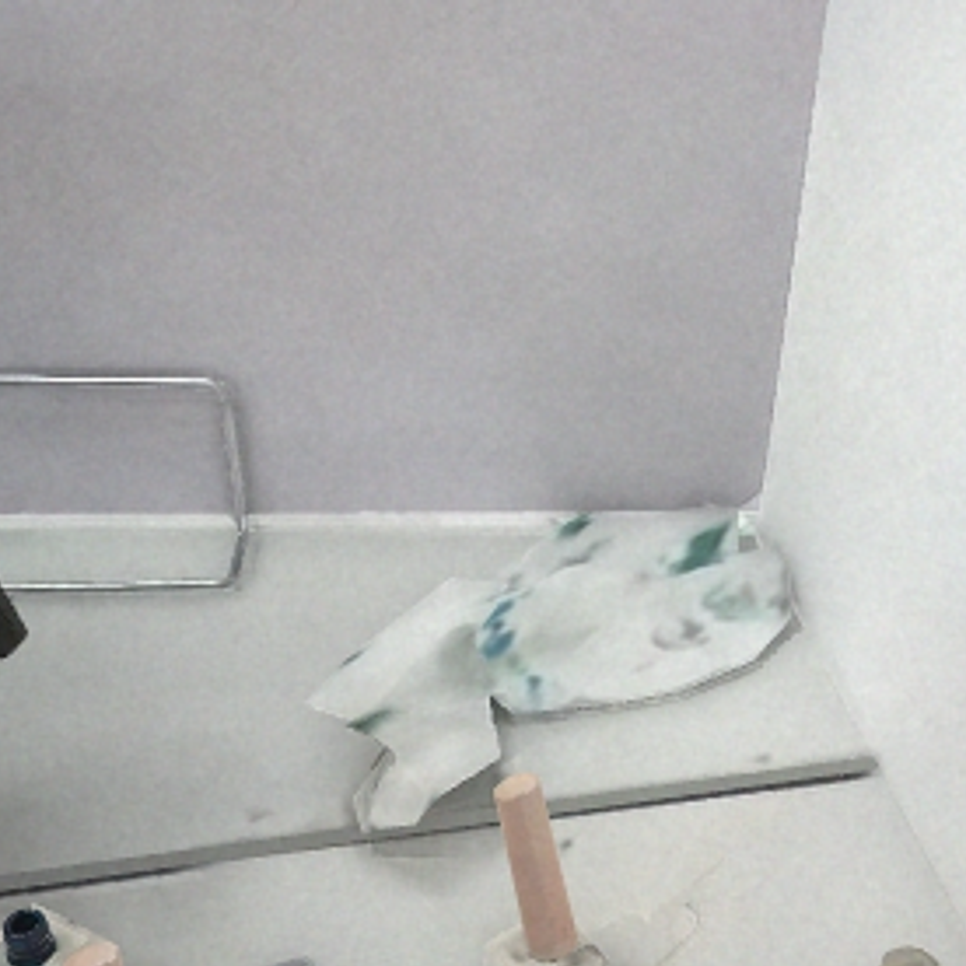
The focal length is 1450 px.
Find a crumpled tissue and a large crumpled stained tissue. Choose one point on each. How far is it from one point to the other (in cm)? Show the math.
Crumpled tissue: at (421, 757), depth ≈ 51.5 cm
Large crumpled stained tissue: at (593, 600), depth ≈ 60.4 cm
Gap in the image plane ≈ 7.6 cm
Depth gap = 60.4 − 51.5 = 8.9 cm
Distance = √(gap in the image plane² + depth gap²) = √(7.6² + 8.9²) = 11.7 cm
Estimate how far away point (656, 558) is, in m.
0.630
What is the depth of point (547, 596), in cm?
59.5
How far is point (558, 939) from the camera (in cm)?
43.0
